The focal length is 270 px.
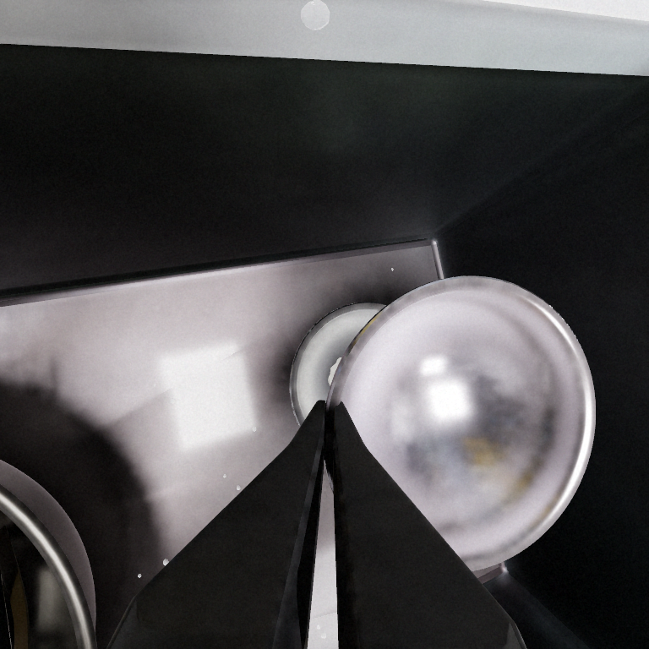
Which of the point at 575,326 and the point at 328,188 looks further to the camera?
the point at 575,326

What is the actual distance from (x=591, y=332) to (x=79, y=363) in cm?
35.7

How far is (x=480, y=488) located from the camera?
0.13 meters

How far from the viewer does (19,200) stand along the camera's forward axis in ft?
0.35

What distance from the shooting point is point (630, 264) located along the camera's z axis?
148 millimetres

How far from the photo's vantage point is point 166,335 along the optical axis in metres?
0.21

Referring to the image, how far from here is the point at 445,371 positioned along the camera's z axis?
153mm

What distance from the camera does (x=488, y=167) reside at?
0.16 m

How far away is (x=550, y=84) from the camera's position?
106mm

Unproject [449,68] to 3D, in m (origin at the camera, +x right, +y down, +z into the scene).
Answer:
(0.042, -0.086, 0.089)

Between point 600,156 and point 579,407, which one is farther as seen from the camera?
point 600,156

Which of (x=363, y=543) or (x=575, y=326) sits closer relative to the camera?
(x=363, y=543)

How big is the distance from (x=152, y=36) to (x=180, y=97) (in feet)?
0.05

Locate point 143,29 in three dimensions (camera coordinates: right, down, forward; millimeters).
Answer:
(-42, -68, 61)

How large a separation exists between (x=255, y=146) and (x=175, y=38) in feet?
0.14

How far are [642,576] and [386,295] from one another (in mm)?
254

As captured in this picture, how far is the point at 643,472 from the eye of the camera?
160mm

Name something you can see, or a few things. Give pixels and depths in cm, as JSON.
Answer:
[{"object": "olive brown utensil", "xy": [11, 586], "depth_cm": 16.7}]
